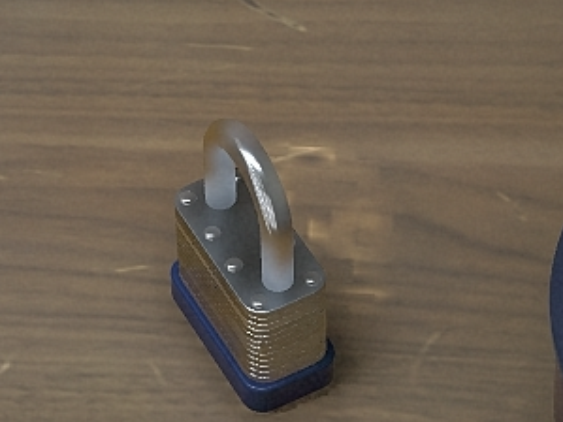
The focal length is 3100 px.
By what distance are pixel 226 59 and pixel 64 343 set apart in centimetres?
11.1

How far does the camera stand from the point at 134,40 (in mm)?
897

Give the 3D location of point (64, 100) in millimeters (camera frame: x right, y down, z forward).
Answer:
(-62, -31, 882)

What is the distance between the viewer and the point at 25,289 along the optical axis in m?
0.837

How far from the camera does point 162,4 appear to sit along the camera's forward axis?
2.971 feet

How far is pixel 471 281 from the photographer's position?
836 mm

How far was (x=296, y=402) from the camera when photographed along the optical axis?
81.1 cm

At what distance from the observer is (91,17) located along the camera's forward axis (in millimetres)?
903

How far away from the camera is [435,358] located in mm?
819

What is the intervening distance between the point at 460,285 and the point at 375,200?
38mm

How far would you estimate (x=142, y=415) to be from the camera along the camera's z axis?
31.85 inches

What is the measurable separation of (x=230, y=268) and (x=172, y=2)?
0.141 meters

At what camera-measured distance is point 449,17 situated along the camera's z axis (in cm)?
90.0

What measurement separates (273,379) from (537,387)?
0.230 feet

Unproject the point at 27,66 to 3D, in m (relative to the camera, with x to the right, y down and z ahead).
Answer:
(-0.073, -0.041, 0.890)

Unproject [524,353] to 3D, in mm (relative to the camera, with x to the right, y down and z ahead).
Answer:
(64, 38, 820)
